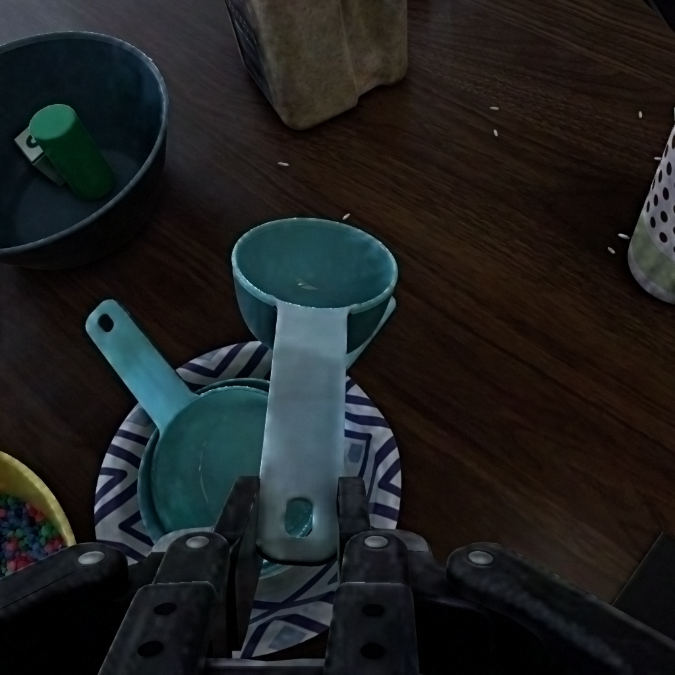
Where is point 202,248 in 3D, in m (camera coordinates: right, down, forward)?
(-0.088, -0.058, 0.409)

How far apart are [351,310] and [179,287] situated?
219 millimetres

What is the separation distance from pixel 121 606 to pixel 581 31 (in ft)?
1.607

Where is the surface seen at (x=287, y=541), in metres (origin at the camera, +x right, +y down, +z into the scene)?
(-0.012, 0.048, 0.147)

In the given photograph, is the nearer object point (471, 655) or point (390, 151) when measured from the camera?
point (471, 655)

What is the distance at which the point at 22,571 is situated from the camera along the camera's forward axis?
0.354ft

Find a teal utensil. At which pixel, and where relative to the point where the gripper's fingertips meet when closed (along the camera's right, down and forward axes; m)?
(341,276), offset (0.011, -0.072, 0.095)

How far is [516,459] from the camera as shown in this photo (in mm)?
328

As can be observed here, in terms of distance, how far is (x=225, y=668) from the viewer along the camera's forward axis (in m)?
0.086

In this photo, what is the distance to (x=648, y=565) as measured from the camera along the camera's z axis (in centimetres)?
29.6

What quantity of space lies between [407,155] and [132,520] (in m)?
0.285

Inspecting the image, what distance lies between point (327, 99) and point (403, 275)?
0.456 feet

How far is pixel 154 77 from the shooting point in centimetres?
39.2

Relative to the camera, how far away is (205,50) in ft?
1.616

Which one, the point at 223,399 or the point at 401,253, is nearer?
the point at 223,399

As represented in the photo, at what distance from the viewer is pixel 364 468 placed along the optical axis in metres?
0.317

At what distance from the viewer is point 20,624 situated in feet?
0.320

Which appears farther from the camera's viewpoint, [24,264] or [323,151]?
[323,151]
